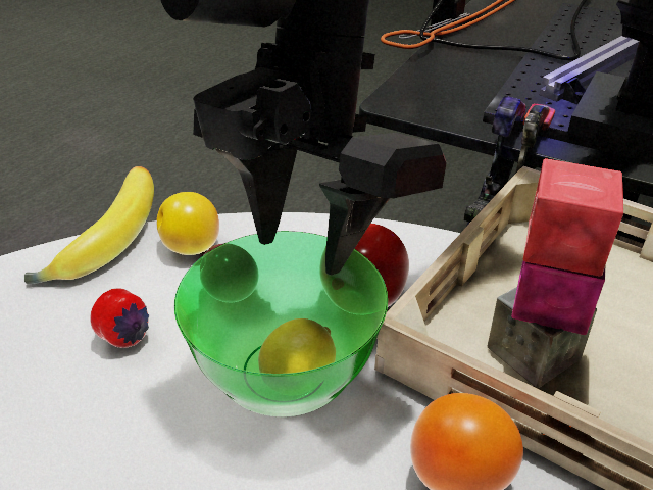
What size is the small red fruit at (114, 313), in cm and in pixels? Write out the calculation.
Physical size ≈ 4.7 cm
Opposite edges: (95, 302), (145, 333)
Size in the image = √((145 - 95)² + (333 - 302)²) = 59 px
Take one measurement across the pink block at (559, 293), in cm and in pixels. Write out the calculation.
Physical size ≈ 5.5 cm
Opposite edges: (517, 284), (597, 301)
Size in the image = √((597 - 517)² + (301 - 284)²) = 82 px
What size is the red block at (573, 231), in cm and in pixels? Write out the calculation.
Physical size ≈ 7.4 cm
Opposite edges: (566, 269), (586, 165)
Size in the image = √((586 - 566)² + (269 - 165)²) = 106 px
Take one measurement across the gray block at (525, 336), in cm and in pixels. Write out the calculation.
Physical size ≈ 7.7 cm
Opposite edges: (490, 327), (583, 352)
Size in the image = √((583 - 490)² + (352 - 327)²) = 96 px
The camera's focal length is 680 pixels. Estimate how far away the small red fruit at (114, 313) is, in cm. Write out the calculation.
Depth = focal length · physical size / size in the image = 680 · 4.7 / 59 = 54.2 cm
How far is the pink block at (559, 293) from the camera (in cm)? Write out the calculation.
Depth = focal length · physical size / size in the image = 680 · 5.5 / 82 = 45.6 cm
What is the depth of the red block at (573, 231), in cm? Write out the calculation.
Depth = focal length · physical size / size in the image = 680 · 7.4 / 106 = 47.5 cm
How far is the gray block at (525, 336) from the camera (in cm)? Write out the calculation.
Depth = focal length · physical size / size in the image = 680 · 7.7 / 96 = 54.5 cm
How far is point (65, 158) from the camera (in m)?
2.228
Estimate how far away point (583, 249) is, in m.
0.459
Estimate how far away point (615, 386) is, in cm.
52.7
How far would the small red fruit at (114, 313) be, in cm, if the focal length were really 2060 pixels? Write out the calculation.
Depth = focal length · physical size / size in the image = 2060 · 4.7 / 59 = 164.1 cm
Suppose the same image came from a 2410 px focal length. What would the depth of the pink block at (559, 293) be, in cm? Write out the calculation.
Depth = focal length · physical size / size in the image = 2410 · 5.5 / 82 = 161.6 cm
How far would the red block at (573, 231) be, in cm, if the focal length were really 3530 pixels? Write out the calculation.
Depth = focal length · physical size / size in the image = 3530 · 7.4 / 106 = 246.4 cm
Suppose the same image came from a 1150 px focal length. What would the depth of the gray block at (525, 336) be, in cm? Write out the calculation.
Depth = focal length · physical size / size in the image = 1150 · 7.7 / 96 = 92.2 cm
